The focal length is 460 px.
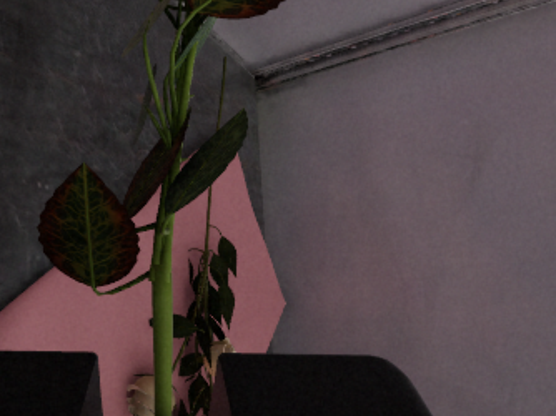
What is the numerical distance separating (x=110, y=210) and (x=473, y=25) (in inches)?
26.00

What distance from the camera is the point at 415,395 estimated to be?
0.168 feet

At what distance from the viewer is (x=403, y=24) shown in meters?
0.67

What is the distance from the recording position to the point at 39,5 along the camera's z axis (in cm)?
33.6

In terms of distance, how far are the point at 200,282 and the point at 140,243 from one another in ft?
0.23

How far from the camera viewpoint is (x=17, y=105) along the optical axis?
1.005 feet

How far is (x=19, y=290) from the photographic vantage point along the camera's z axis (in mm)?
293

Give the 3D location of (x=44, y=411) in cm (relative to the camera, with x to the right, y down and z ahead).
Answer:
(-2.1, 1.8, 3.9)

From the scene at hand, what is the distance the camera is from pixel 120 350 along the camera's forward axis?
369mm

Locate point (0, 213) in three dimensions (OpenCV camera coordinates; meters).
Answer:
(-0.191, 0.004, 0.285)

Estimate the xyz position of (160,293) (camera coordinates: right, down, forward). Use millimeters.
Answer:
(-36, 24, 134)

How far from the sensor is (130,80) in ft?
1.44

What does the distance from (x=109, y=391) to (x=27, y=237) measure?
5.38 inches

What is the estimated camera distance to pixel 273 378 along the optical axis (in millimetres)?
49

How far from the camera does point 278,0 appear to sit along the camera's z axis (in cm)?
13.3
